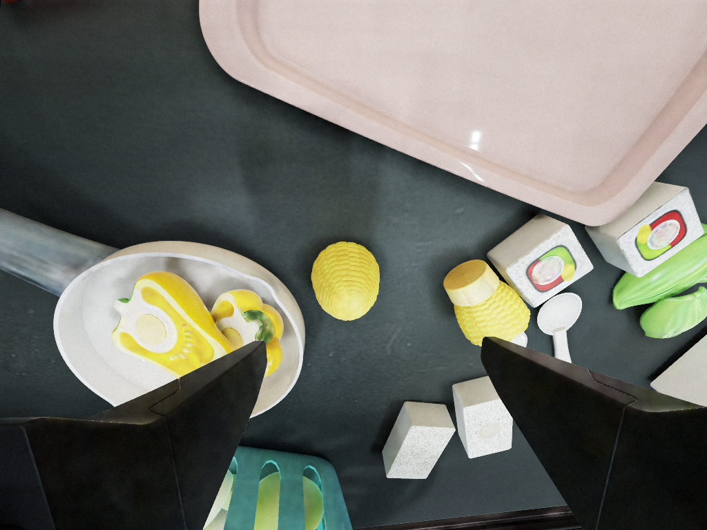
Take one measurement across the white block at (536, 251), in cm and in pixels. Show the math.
Real span ≈ 4.2 cm
Opposite edges: (518, 228), (564, 288)
Apparent span = sqrt((564 - 518)^2 + (288 - 228)^2) = 76 px
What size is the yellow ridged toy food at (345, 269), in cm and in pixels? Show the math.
Real span ≈ 4.3 cm
Opposite edges: (345, 241), (345, 320)
Apparent span = 320 - 241 = 79 px
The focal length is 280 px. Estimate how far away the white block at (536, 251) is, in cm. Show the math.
Distance from the camera = focal length * real span / apparent span = 280 * 4.2 / 76 = 15.5 cm
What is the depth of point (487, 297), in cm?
14.9
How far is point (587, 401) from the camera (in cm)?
6.5
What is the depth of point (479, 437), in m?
0.22
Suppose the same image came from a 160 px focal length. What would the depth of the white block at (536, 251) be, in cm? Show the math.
Distance from the camera = focal length * real span / apparent span = 160 * 4.2 / 76 = 8.8 cm
